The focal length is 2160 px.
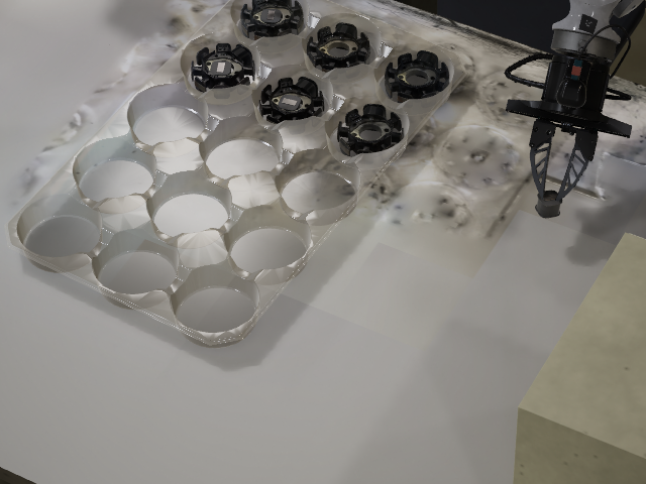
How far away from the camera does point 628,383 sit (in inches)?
84.82

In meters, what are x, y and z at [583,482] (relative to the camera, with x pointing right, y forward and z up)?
(0.262, 2.170, -0.242)

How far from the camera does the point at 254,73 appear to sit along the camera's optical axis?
2816 millimetres

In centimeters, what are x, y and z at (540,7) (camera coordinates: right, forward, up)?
(34.8, 345.2, 37.5)

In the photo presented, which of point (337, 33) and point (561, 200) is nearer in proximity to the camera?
point (561, 200)

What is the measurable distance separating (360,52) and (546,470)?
2.691ft

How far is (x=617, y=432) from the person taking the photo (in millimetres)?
2114

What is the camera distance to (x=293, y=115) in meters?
2.75

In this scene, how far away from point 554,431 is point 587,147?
511 millimetres

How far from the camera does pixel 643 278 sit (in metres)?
2.25

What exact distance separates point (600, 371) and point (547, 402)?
0.221 ft

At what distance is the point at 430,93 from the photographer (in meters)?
2.77

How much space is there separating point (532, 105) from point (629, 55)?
1.55 metres

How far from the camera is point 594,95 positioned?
253.6 cm

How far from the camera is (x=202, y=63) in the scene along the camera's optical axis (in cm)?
281.4

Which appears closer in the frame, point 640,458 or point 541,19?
point 640,458

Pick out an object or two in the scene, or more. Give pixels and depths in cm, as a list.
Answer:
- dark grey spool [551,208]: 256.0 cm
